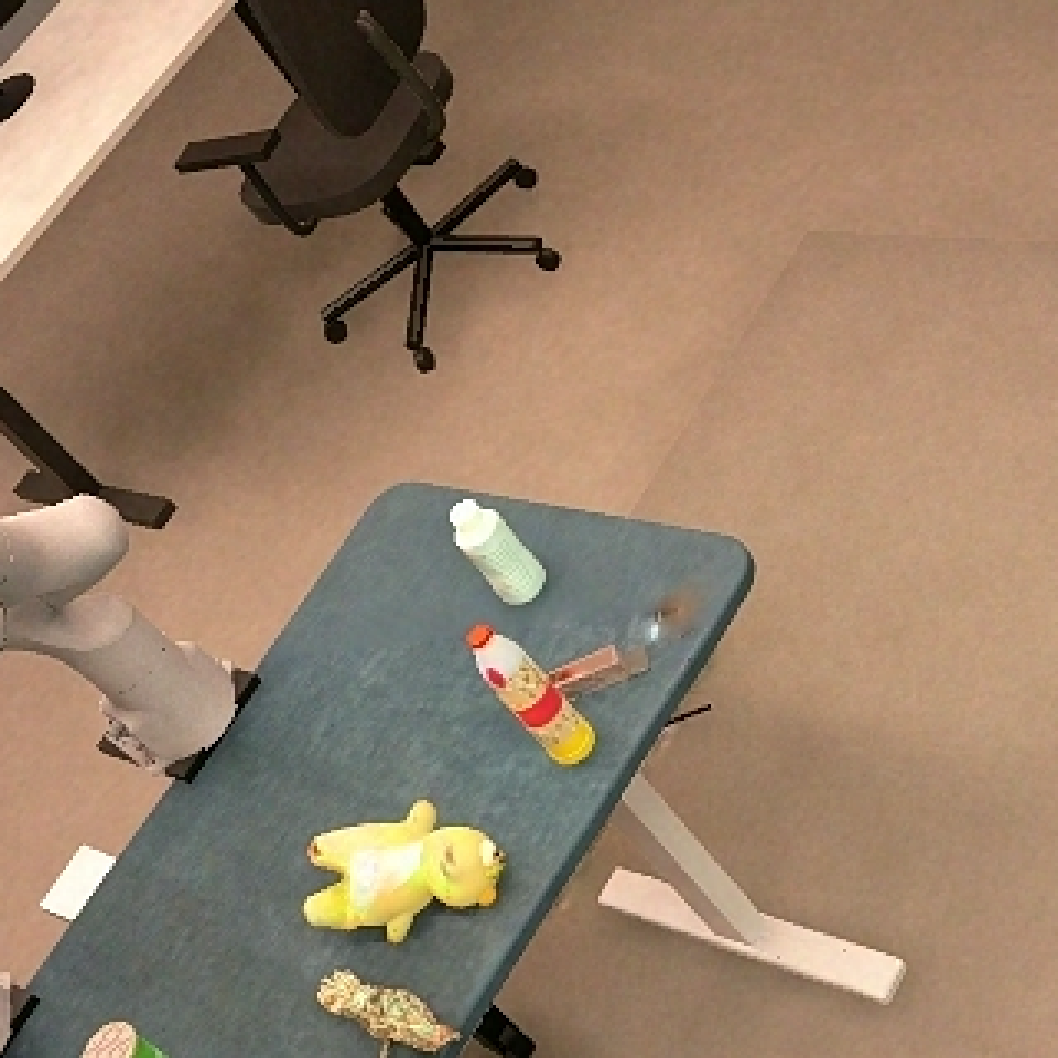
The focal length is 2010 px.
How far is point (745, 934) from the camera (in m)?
3.100
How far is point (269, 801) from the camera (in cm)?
258.6
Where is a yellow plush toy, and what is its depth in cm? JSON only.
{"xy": [398, 877], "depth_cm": 228.3}
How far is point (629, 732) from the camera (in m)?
2.368
